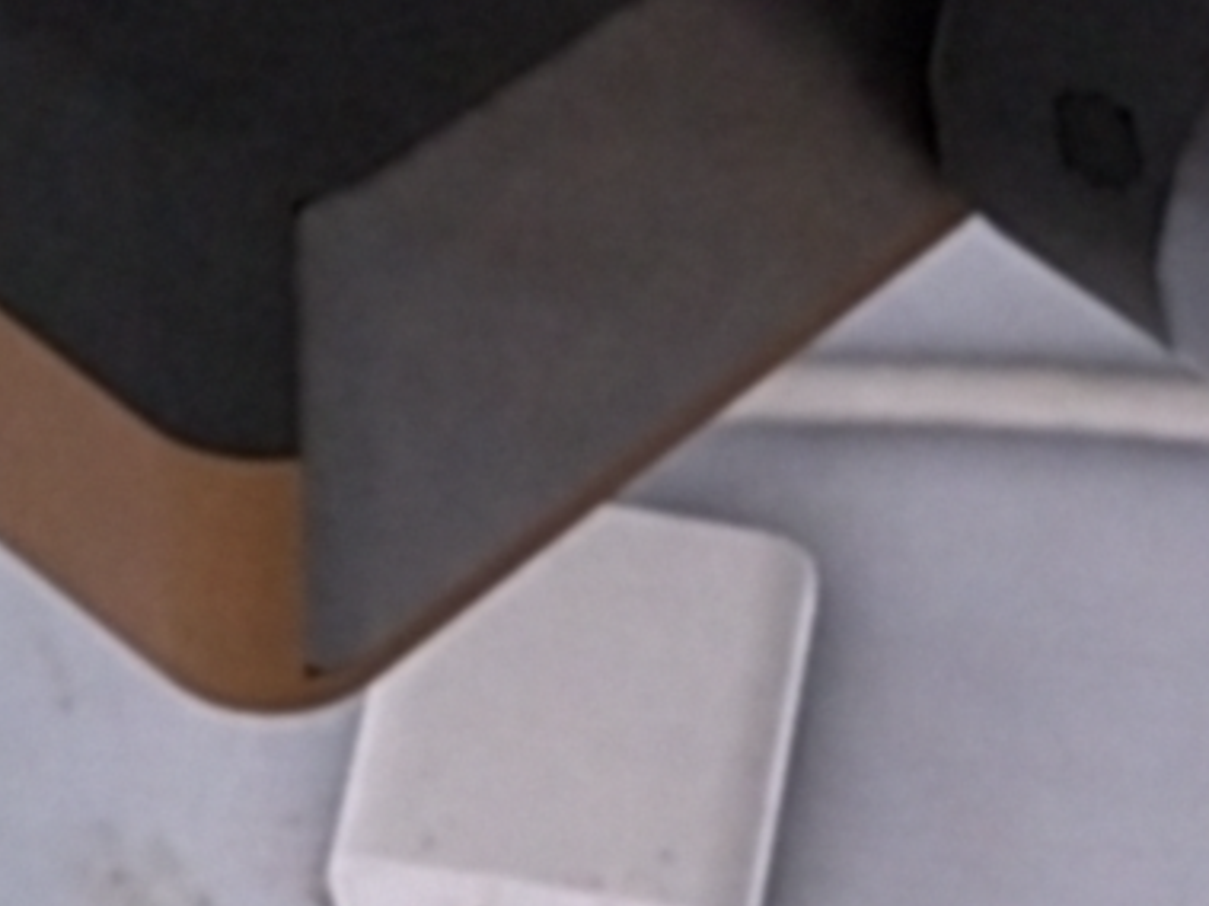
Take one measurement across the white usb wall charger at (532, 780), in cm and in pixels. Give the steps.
Actual span ~ 4.7 cm
Edges: (357, 749), (771, 823)
Apparent span = sqrt((771 - 357)**2 + (823 - 749)**2) = 421 px
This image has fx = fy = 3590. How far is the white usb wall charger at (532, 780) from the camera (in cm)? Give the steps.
Depth = focal length * actual span / apparent span = 3590 * 4.7 / 421 = 40.1 cm
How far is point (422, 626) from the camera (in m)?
0.15
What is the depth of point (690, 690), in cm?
40.1
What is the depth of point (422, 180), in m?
0.13
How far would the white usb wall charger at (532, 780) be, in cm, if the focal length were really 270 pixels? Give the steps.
Depth = focal length * actual span / apparent span = 270 * 4.7 / 421 = 3.0 cm
